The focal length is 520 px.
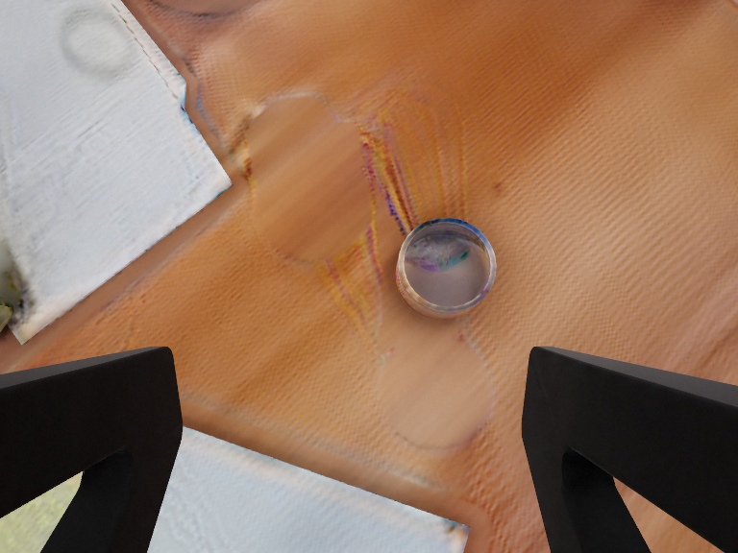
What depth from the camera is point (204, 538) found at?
0.431ft

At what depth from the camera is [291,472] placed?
13.6 cm

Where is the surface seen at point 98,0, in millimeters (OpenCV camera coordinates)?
(-90, -92, 172)

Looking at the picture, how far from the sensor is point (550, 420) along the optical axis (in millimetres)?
62

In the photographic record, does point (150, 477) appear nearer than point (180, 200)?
Yes

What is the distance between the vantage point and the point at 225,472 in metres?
0.135

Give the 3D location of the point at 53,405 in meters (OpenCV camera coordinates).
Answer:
(-0.027, 0.011, 0.044)

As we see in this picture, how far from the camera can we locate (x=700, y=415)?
36 mm

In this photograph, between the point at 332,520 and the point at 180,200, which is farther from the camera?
the point at 180,200

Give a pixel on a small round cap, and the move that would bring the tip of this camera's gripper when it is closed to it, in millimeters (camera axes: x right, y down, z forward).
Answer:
[434, 259], offset (22, -21, 79)

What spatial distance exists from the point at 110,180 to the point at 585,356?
0.486 feet

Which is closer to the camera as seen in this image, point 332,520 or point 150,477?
point 150,477

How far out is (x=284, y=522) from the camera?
133mm

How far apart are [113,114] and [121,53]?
0.022m

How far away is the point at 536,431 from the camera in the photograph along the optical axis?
0.221 ft

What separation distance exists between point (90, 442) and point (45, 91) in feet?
0.512

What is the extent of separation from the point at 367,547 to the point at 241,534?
3.2 centimetres

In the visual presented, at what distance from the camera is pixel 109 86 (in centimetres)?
16.5
